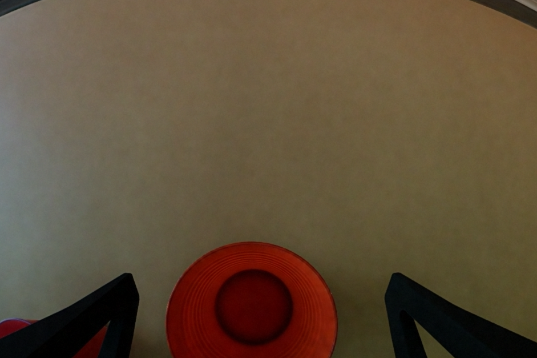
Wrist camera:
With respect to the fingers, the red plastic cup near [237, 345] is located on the left.
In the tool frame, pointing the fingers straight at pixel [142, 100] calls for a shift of 10 centimetres to the left and 4 centimetres up.
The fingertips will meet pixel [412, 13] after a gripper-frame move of 18 centimetres to the right, 14 centimetres up and 27 centimetres forward.
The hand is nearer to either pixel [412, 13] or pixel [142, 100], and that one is pixel [142, 100].
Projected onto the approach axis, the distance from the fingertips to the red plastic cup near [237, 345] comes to 4 centimetres.
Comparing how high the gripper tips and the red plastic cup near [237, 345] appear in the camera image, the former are higher.
